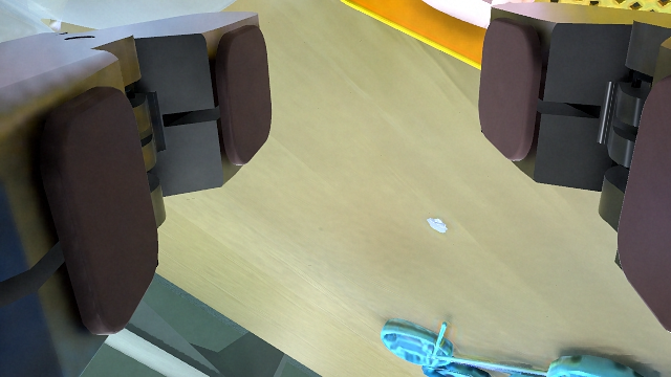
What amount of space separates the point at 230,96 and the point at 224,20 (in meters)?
0.02

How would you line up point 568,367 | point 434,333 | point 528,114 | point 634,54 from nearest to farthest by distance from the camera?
point 634,54 → point 528,114 → point 568,367 → point 434,333

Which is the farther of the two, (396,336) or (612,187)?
(396,336)

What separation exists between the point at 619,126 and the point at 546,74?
0.02 meters

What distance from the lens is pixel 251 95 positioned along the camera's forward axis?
0.12 meters

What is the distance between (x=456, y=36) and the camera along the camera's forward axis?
0.24 meters

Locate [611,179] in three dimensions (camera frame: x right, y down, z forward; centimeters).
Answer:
(5.1, -0.2, 9.7)

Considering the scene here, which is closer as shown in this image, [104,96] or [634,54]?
[104,96]

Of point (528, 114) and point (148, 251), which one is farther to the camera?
point (528, 114)

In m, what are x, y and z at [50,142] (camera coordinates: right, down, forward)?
(-0.030, -0.005, 0.055)

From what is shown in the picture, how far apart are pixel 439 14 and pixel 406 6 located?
0.053 feet

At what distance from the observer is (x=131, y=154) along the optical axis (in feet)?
0.24

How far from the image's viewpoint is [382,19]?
23.7 centimetres

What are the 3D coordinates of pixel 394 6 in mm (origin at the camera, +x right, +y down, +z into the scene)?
(27, -84, 241)

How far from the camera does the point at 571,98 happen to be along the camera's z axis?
0.338 ft

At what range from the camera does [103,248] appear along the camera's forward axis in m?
0.06

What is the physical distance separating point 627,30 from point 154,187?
0.09 m

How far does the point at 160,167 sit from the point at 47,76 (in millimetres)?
50

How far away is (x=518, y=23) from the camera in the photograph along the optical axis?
112 mm

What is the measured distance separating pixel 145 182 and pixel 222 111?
0.04m

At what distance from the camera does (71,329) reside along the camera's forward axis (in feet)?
0.20

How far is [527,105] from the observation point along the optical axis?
0.354ft

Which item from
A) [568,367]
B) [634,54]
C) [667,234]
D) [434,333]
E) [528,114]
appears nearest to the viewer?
[667,234]
